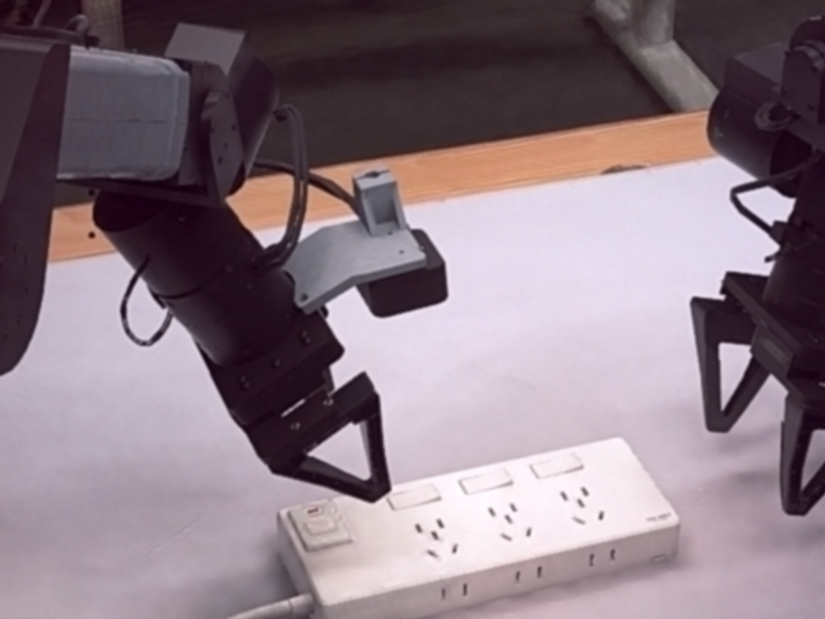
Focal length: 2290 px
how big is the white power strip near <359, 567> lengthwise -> 0.2 meters.
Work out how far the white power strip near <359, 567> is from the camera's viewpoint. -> 1.3 meters.
